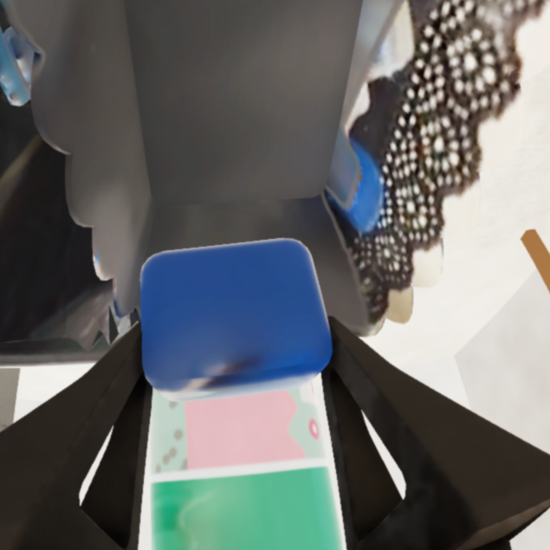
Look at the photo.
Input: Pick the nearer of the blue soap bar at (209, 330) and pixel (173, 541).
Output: the blue soap bar at (209, 330)
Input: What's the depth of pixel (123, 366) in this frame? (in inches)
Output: 3.1 inches
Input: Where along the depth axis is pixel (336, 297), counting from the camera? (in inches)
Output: 7.0 inches
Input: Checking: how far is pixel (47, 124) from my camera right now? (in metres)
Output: 0.072 metres
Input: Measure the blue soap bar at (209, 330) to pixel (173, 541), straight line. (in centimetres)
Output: 10.2 centimetres
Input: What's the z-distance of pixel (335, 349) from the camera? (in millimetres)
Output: 98 millimetres
